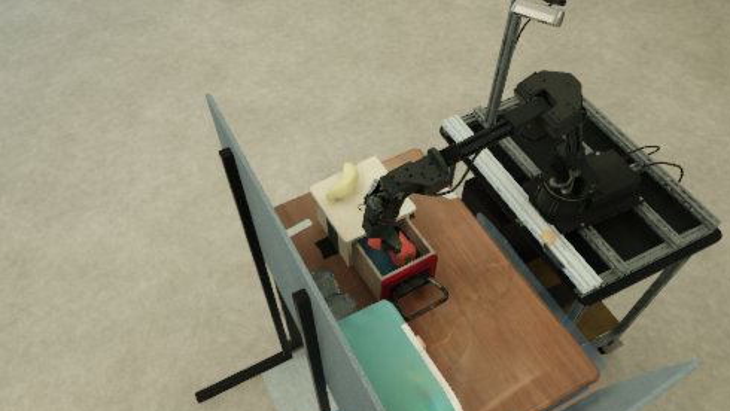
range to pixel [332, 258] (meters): 1.10
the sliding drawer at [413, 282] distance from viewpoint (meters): 1.01
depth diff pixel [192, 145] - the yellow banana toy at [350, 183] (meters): 1.14
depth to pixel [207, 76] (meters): 2.42
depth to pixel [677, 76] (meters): 2.38
